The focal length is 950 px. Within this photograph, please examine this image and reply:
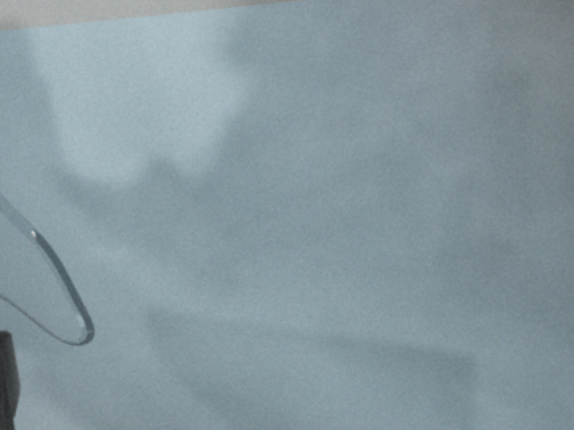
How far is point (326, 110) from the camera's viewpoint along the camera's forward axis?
0.417 ft

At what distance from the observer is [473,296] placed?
0.447 ft

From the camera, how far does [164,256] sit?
15.1 cm

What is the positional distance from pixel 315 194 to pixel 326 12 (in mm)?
27

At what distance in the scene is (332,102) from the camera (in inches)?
4.97

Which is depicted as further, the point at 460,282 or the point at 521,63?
the point at 460,282

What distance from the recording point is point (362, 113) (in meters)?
0.126

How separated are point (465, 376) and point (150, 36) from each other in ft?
0.225

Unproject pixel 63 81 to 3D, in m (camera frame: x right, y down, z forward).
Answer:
(-0.032, -0.019, 0.138)

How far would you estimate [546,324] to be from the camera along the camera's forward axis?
13.5 cm

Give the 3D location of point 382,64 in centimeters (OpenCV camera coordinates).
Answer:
(1.2, -1.9, 12.1)

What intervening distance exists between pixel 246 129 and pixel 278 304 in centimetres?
3.1

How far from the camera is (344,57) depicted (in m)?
0.122

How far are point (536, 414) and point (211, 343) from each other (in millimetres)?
53

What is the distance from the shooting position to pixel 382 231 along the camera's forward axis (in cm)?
13.5

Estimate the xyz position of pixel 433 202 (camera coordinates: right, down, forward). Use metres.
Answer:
(0.020, -0.002, 0.130)

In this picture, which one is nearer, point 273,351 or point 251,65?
point 251,65

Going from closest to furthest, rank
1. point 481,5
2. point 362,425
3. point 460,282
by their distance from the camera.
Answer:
point 481,5 → point 460,282 → point 362,425

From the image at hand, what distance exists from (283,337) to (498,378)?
3.4 centimetres

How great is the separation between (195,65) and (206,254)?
0.032 metres

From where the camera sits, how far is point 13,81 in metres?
0.141

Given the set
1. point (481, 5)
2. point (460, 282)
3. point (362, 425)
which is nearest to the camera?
point (481, 5)
